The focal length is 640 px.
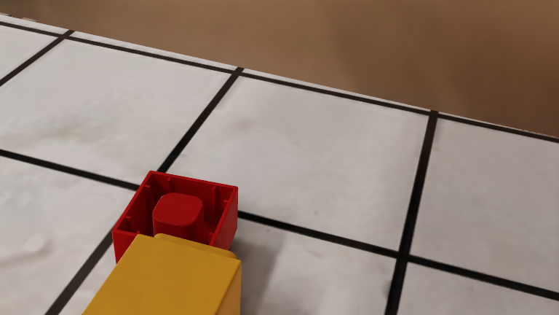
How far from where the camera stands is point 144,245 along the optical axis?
0.179m

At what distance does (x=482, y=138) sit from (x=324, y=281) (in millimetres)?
119

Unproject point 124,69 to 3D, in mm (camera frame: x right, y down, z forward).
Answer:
(-78, -44, 321)

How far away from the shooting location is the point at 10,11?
46.6 centimetres

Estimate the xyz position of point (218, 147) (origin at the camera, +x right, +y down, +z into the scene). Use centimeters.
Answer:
(-2.6, -0.4, 27.2)

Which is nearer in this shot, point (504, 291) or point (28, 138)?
point (504, 291)

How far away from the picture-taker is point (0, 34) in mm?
343

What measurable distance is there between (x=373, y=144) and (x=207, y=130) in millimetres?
73

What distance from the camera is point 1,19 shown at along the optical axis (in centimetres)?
35.7

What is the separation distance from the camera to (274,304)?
0.206m

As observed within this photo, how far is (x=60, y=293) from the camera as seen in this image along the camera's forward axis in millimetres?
204

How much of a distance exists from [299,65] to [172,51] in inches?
3.61

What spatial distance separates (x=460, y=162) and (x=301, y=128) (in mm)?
71

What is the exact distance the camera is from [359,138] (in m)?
0.284

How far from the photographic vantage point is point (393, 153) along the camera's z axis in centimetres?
27.7

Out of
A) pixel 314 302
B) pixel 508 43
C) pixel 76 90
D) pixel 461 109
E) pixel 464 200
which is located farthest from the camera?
pixel 461 109

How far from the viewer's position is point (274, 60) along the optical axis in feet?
1.384

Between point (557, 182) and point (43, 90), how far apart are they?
23.4cm

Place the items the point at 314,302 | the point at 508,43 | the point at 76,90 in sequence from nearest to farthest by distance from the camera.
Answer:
the point at 314,302 → the point at 76,90 → the point at 508,43

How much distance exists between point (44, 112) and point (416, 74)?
22.3 cm

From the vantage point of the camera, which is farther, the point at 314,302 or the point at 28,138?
the point at 28,138

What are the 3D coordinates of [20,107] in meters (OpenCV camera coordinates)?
(-0.117, -0.023, 0.288)

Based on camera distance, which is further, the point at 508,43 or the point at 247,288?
the point at 508,43
